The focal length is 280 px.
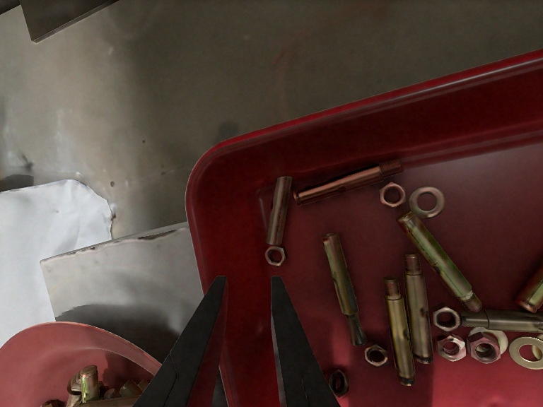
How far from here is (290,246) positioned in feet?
0.533

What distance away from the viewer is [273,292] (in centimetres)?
10.7

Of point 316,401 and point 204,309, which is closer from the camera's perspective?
point 316,401

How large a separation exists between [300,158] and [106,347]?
0.538ft

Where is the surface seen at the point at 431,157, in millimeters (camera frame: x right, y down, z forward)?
(77, -22, 136)

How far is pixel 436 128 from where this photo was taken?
0.378ft

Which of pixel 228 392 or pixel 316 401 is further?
pixel 228 392

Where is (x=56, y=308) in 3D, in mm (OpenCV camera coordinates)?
(-174, 85, 230)

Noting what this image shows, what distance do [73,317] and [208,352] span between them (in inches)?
7.73

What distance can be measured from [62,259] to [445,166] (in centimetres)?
26.9

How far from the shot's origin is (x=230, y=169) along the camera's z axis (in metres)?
0.134

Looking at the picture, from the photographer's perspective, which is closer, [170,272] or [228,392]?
[228,392]

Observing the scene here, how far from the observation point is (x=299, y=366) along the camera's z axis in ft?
0.275

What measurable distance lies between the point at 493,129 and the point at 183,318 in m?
0.204

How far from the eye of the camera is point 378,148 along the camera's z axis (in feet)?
0.419

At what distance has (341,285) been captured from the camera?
0.483 feet

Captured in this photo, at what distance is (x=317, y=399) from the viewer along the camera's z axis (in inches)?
3.01
